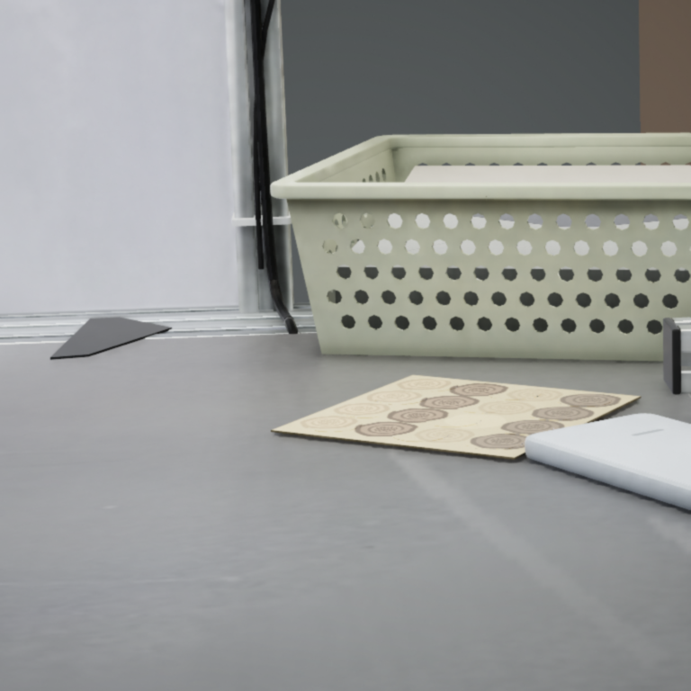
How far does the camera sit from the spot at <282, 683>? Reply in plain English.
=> Somewhere near 657 millimetres.
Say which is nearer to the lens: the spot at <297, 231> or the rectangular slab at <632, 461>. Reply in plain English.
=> The rectangular slab at <632, 461> is closer to the camera.
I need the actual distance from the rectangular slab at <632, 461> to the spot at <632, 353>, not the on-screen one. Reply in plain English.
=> 228 millimetres
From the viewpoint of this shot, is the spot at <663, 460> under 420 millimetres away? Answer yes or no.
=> no
